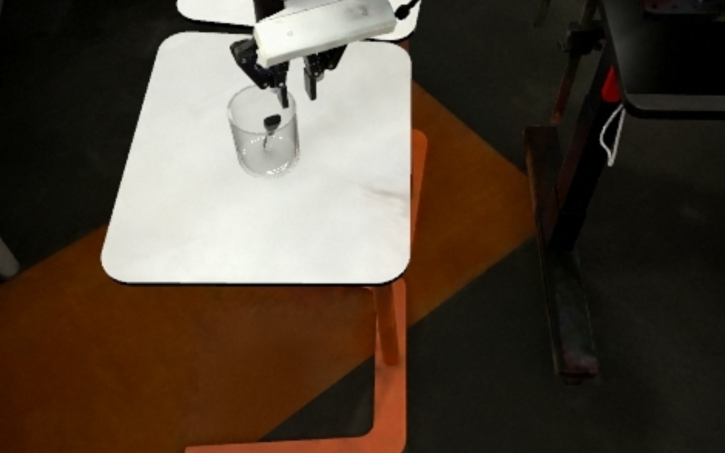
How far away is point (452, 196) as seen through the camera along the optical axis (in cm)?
172.9

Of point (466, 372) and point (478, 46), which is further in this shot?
point (478, 46)

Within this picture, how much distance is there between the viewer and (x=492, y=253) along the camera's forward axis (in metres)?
1.642

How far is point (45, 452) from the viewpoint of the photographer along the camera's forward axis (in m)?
1.395

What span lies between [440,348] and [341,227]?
2.203ft

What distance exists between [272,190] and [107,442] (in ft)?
2.390

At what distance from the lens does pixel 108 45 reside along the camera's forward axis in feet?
6.592

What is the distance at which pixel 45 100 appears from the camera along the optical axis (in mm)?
1895

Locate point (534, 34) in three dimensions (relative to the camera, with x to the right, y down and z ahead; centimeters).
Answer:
(45.8, -51.1, 204.0)

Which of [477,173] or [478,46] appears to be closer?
[477,173]

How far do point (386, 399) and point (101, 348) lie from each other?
569 mm

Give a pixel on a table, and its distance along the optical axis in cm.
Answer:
(190, 199), 93.7 cm

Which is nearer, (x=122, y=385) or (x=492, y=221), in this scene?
(x=122, y=385)

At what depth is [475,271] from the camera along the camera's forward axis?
161.5 cm

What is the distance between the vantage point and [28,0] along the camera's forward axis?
211.0 centimetres

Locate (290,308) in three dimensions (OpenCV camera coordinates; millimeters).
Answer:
(-146, 168, 1564)

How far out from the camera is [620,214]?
5.585ft

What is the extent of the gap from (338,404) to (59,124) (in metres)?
0.984
